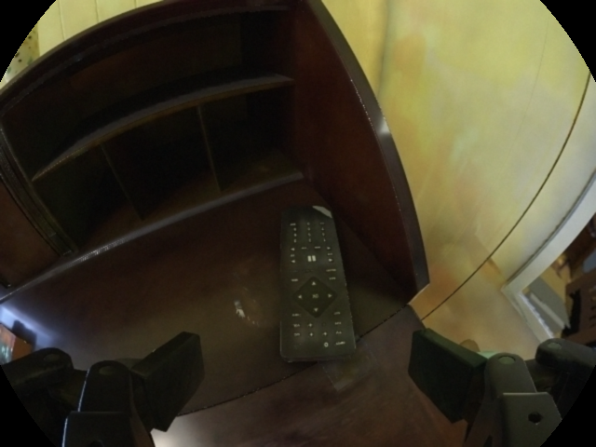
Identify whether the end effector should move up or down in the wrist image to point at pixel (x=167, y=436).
down

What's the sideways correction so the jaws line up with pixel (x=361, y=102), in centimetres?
right 4.8

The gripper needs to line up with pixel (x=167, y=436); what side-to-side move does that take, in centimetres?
left 11.3

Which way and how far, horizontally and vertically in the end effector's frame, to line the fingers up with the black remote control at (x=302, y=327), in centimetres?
left 0.1, down 1.6

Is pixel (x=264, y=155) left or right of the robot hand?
left

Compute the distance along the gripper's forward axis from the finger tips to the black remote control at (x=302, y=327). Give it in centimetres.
7.2

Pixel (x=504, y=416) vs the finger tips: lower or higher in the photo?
lower

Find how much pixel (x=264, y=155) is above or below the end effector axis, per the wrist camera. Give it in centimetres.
up 19.4

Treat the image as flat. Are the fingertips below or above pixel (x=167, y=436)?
above

